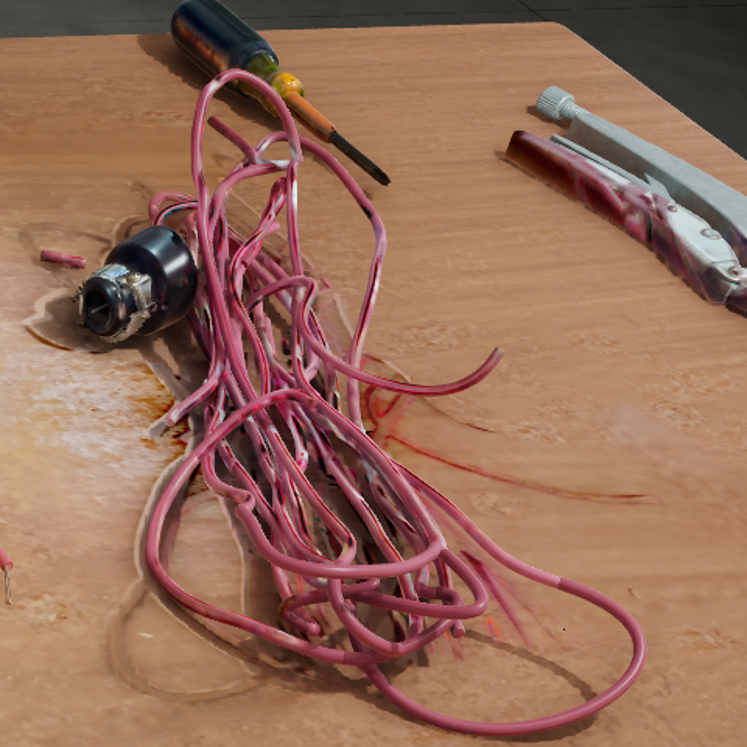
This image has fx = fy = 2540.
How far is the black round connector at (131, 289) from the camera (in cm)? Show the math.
True size ≈ 4.2 cm
Edges: (81, 314), (194, 258)
Size in the image = sqrt((194 - 81)^2 + (314 - 258)^2) = 126 px
Depth = focal length * true size / size in the image = 2540 * 4.2 / 126 = 84.7 cm
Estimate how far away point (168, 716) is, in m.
0.684
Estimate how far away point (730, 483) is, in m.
0.861
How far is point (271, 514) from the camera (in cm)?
76.2
